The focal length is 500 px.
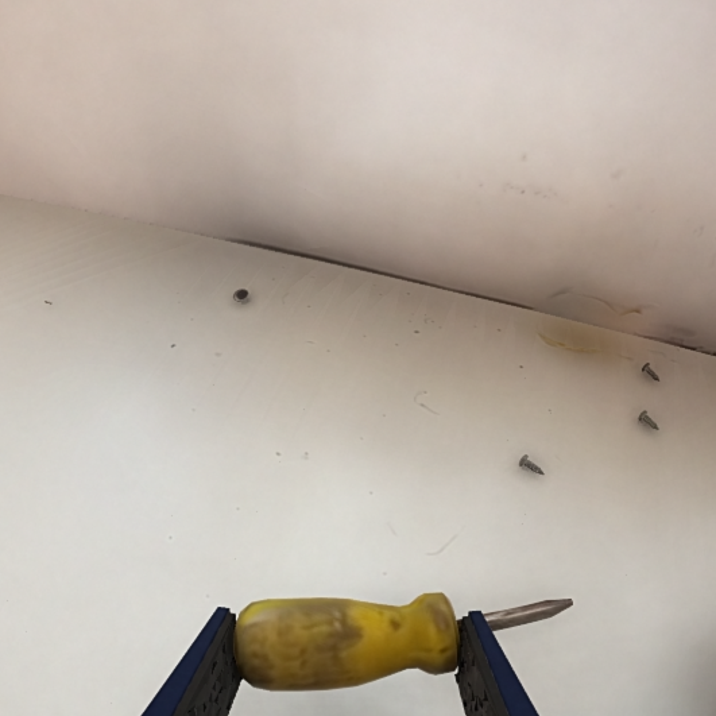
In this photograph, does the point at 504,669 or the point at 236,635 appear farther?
the point at 236,635

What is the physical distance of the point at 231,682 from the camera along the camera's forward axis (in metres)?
0.12

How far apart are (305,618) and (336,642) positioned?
0.01 meters

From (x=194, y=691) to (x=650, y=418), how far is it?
0.26 m

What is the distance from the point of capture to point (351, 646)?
0.396 feet

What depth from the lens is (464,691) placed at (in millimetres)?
117

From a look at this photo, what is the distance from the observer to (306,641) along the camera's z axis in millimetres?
120

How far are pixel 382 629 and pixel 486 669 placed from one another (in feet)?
0.11

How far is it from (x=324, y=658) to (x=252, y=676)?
21 millimetres

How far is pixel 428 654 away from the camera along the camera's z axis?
0.401 feet

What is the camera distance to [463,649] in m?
0.12

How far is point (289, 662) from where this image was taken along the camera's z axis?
117mm

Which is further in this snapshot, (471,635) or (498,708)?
(471,635)

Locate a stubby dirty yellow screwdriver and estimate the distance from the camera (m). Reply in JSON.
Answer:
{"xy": [336, 626], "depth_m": 0.124}

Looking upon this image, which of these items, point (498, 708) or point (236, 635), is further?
point (236, 635)

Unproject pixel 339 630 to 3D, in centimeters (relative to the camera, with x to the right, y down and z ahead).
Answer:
(-0.5, 7.5, 12.3)

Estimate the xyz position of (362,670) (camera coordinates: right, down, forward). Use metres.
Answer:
(0.001, 0.087, 0.120)

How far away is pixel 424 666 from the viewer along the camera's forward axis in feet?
0.41
